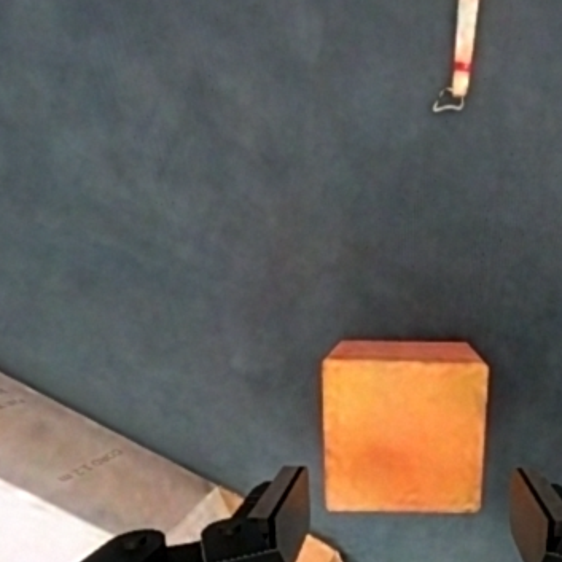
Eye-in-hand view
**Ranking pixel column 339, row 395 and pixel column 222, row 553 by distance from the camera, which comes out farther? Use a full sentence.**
Ranking pixel column 339, row 395 and pixel column 222, row 553 by depth, the farther comes out as pixel column 339, row 395.

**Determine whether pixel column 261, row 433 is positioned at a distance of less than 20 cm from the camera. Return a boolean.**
false

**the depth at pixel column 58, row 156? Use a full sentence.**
The estimated depth of pixel column 58, row 156 from the camera is 30.2 cm.

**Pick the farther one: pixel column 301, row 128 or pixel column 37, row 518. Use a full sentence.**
Between pixel column 301, row 128 and pixel column 37, row 518, the object deeper in the scene is pixel column 301, row 128.

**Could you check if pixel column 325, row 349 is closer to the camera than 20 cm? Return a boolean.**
false

